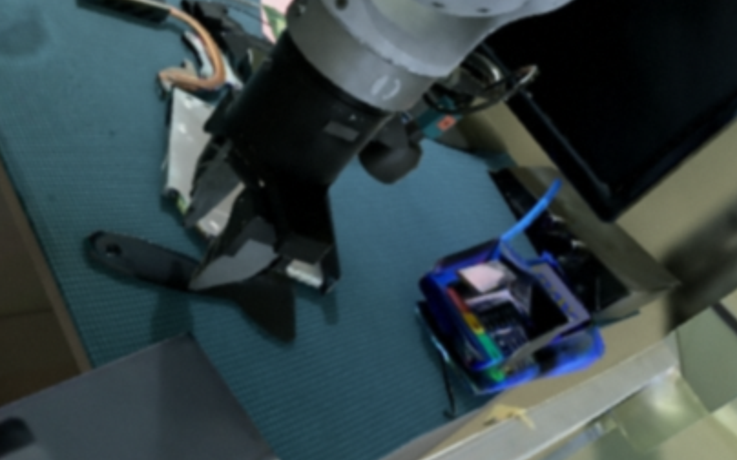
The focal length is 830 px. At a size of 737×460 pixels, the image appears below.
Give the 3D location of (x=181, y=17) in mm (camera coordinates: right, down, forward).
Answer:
(-155, -176, 662)

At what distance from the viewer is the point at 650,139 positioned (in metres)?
0.736

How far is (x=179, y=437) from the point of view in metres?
0.346

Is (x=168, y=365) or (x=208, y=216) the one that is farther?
(x=208, y=216)

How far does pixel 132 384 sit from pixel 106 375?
0.039 ft

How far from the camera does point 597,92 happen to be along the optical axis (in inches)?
30.04

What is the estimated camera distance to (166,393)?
0.356 m

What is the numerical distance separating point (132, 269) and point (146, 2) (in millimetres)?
272

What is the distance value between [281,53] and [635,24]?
0.464m

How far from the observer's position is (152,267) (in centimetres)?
47.3

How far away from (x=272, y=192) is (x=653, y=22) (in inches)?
18.67

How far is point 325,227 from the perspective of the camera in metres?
0.395

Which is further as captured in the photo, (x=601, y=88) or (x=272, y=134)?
(x=601, y=88)

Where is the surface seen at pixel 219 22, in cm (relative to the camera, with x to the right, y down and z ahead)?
(-12.8, -17.8, 69.2)

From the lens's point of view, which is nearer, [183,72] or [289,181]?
[289,181]

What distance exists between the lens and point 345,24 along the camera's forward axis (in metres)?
0.344

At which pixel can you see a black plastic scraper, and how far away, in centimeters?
(259, 289), 52.2 centimeters

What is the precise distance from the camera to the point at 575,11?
2.540ft
